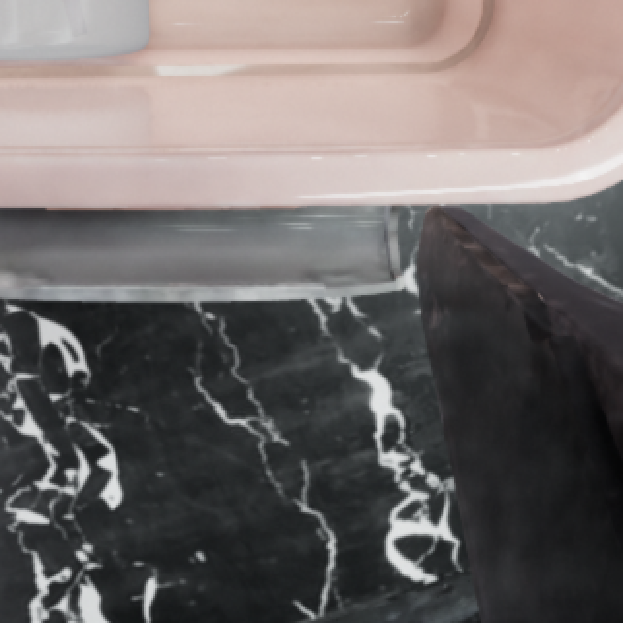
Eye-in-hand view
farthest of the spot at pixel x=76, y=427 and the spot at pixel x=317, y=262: The spot at pixel x=76, y=427.
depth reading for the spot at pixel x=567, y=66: 249 mm.
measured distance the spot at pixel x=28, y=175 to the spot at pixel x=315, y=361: 190 mm.
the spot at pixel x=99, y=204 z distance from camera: 214 mm.
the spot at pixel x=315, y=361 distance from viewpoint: 385 mm.
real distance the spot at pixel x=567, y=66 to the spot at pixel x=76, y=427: 225 mm.
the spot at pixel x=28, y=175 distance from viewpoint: 210 mm.
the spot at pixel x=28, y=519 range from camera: 396 mm.
